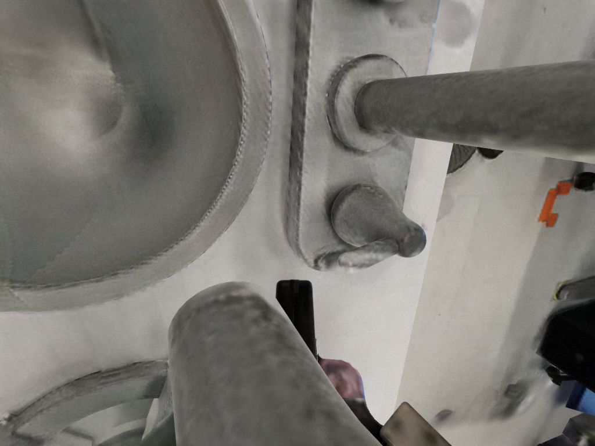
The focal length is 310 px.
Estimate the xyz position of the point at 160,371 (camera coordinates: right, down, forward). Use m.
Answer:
(-0.064, 0.070, 0.145)

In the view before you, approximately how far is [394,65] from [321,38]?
0.03 m

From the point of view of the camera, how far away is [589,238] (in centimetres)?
112.8

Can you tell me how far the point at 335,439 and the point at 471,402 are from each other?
153.7cm

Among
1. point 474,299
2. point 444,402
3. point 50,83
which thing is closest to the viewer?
point 50,83

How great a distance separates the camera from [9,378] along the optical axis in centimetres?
12.8

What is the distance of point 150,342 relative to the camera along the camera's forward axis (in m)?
0.15

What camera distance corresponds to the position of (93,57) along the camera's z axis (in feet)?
0.47

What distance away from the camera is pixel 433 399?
1.11 metres

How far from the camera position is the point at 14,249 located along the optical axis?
127 mm

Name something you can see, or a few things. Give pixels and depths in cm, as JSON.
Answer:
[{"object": "toy tap knob", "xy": [375, 220], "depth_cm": 11.7}]

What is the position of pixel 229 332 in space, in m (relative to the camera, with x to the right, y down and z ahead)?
(-0.009, 0.014, 0.040)

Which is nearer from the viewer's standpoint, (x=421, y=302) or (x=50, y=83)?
(x=50, y=83)

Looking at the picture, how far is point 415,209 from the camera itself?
179 mm

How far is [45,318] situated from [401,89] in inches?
6.33

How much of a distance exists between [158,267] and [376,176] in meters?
0.10

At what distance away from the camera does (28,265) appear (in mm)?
125

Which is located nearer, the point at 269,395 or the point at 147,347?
the point at 269,395
